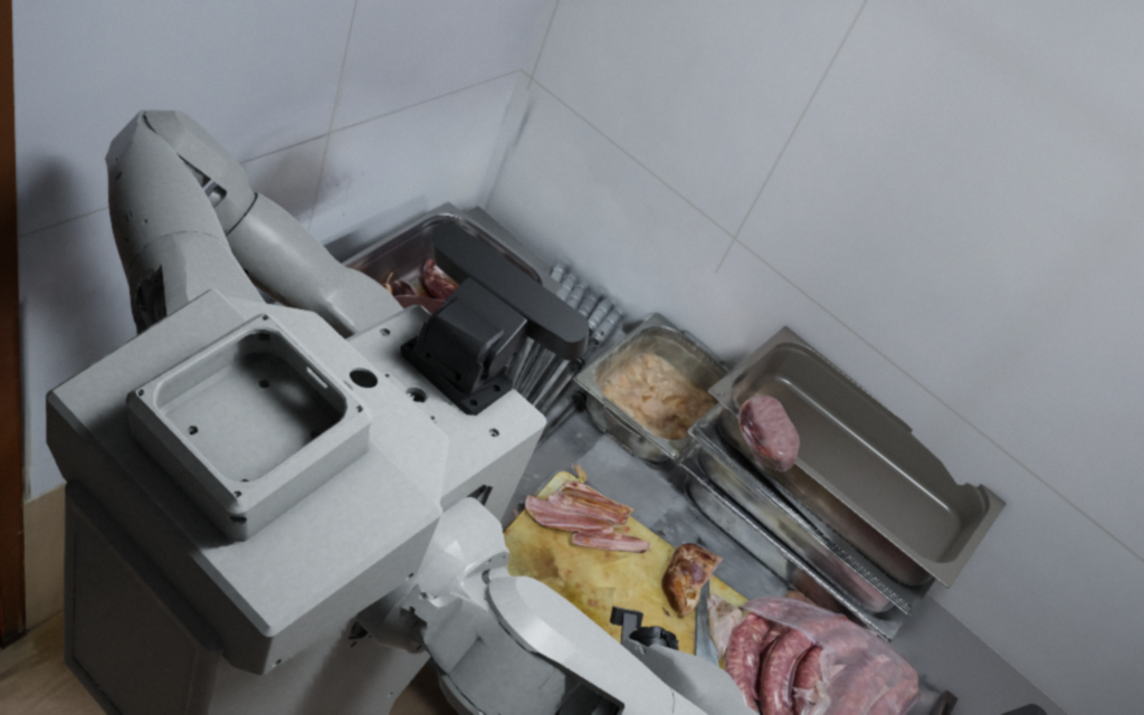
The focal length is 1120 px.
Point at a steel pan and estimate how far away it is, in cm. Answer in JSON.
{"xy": [903, 534], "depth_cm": 211.2}
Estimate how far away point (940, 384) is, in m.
2.107
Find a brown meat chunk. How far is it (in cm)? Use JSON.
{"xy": [683, 581], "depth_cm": 204.5}
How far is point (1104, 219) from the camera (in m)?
1.800
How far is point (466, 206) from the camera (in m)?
2.688
